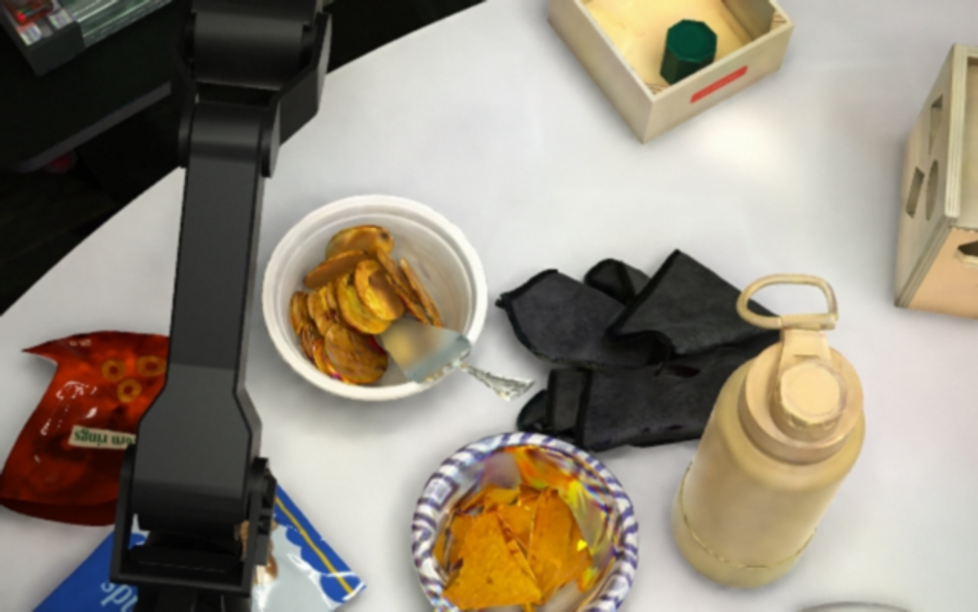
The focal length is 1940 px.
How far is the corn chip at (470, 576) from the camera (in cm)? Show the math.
Real size ≈ 5.7 cm
Endpoints: (443, 590), (520, 552)
Size in the image = √((520 − 443)² + (590 − 552)²) = 86 px
Distance = focal length × real size ÷ size in the image = 1940 × 5.7 ÷ 86 = 128.6 cm
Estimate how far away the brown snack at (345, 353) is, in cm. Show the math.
Real size ≈ 4.9 cm
Endpoints: (322, 345), (387, 367)
Size in the image = √((387 − 322)² + (367 − 345)²) = 69 px
Distance = focal length × real size ÷ size in the image = 1940 × 4.9 ÷ 69 = 137.8 cm
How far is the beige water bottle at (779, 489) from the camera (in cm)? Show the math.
Real size ≈ 8.7 cm
Endpoints: (696, 451), (825, 511)
Size in the image = √((825 − 696)² + (511 − 451)²) = 142 px
Distance = focal length × real size ÷ size in the image = 1940 × 8.7 ÷ 142 = 118.9 cm
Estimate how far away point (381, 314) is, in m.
1.353
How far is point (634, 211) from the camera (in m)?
1.434
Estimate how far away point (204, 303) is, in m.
1.022
